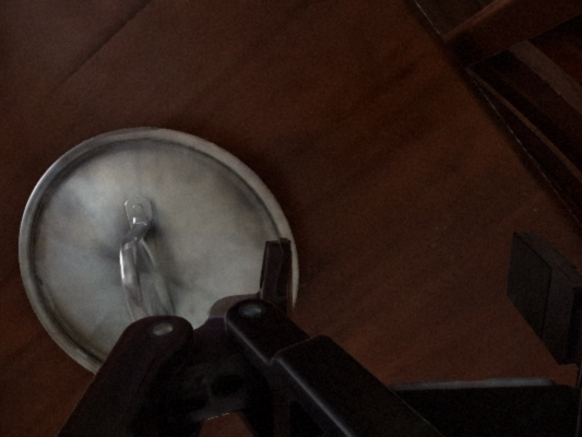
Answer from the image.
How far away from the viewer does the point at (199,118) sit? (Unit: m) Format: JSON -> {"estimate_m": 0.389}
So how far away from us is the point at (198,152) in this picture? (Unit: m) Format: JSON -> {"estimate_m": 0.358}
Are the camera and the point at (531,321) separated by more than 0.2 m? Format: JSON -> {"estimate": false}
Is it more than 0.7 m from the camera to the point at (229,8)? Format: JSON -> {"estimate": false}
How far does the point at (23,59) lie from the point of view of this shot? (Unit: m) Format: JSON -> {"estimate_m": 0.389}
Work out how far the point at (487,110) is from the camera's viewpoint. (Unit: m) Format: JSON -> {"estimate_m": 0.371}
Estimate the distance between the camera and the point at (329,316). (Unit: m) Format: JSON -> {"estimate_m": 0.417}
